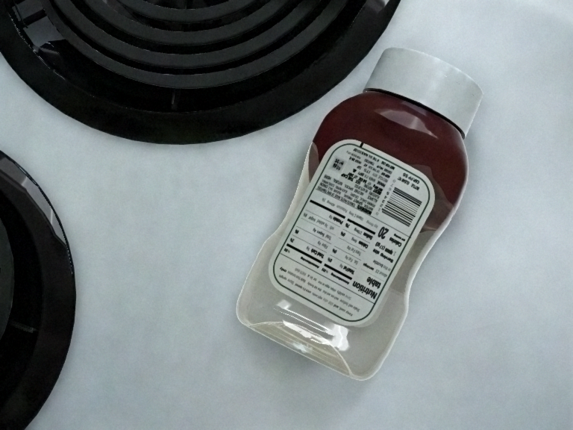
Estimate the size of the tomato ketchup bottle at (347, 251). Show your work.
Actual size ≈ 12.3 cm
Edge pixels: (299, 353), (419, 103)
Size in pixels = √((419 − 299)² + (353 − 103)²) = 277 px
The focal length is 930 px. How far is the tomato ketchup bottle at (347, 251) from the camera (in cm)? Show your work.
Depth = focal length × actual size ÷ size in pixels = 930 × 12.3 ÷ 277 = 41.3 cm
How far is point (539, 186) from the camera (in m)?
0.458
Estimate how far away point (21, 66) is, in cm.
49.4
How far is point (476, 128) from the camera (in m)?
0.466
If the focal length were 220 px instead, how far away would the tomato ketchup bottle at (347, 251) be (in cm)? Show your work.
Depth = focal length × actual size ÷ size in pixels = 220 × 12.3 ÷ 277 = 9.8 cm
